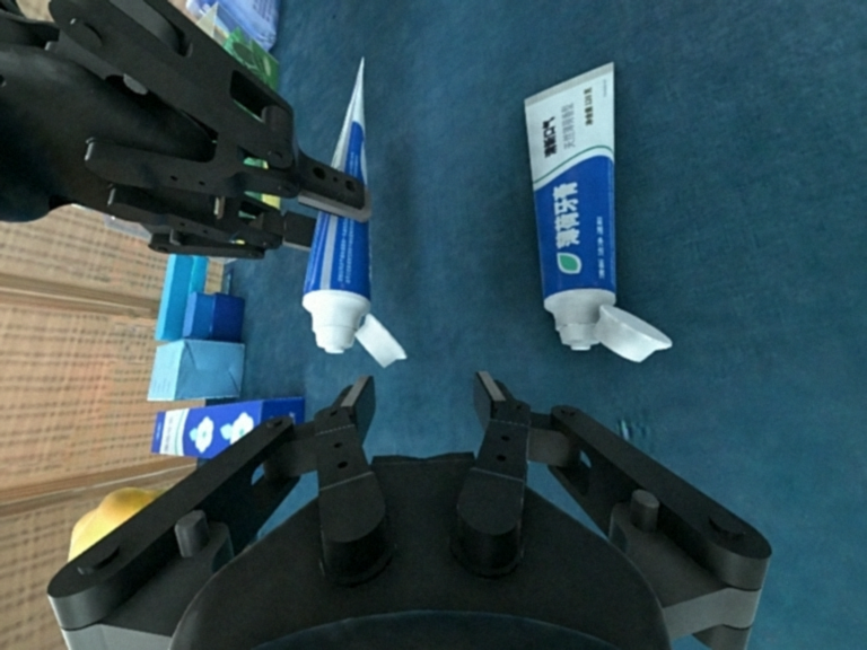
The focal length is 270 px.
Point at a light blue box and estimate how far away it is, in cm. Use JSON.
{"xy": [180, 367], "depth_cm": 31.4}
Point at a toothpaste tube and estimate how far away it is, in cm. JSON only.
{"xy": [566, 251], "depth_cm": 15.1}
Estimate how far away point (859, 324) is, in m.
0.118
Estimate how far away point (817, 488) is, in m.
0.116
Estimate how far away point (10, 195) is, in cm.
9.5
